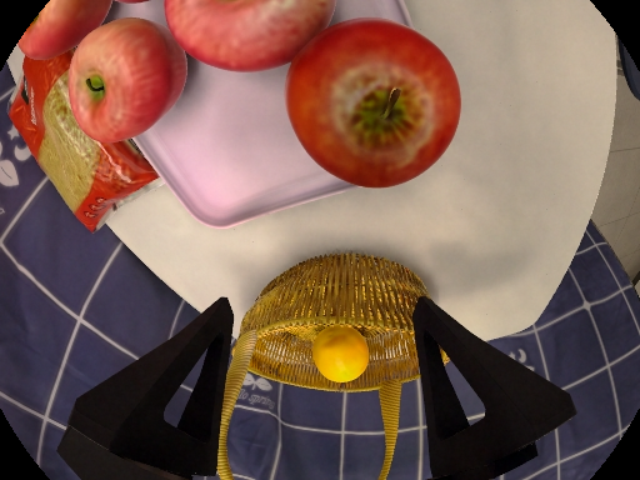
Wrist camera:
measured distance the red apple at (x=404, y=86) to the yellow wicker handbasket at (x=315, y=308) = 16 centimetres.
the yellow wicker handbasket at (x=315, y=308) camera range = 19 centimetres.
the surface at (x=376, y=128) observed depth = 9 centimetres.
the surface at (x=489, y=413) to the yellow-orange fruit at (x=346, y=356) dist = 27 centimetres.
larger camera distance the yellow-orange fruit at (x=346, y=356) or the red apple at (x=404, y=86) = The yellow-orange fruit.
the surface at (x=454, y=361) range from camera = 7 centimetres.
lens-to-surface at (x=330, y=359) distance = 29 centimetres.
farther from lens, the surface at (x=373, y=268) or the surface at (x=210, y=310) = The surface at (x=373, y=268).
